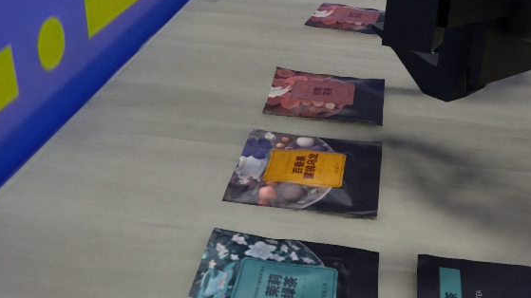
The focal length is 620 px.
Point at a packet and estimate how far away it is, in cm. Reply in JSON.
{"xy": [302, 179], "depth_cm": 38.7}
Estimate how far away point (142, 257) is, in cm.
32.3
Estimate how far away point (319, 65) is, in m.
0.558
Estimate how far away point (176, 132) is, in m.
0.439
